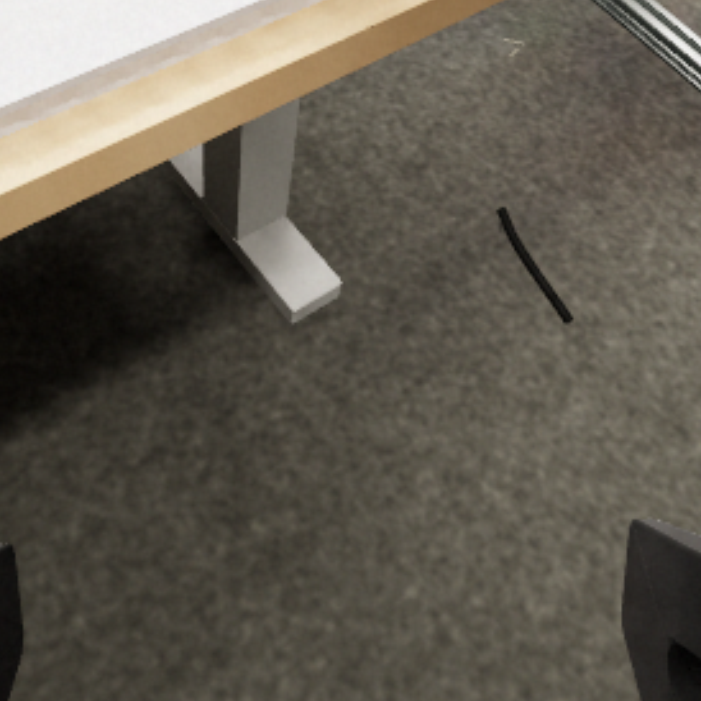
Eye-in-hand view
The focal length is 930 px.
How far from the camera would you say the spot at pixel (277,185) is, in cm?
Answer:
101.0
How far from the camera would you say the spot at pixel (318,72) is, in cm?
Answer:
39.9
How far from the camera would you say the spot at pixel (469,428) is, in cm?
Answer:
101.4
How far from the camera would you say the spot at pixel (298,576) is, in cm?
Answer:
91.7
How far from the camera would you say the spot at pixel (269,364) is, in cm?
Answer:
101.9
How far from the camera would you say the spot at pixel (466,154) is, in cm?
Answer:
119.8
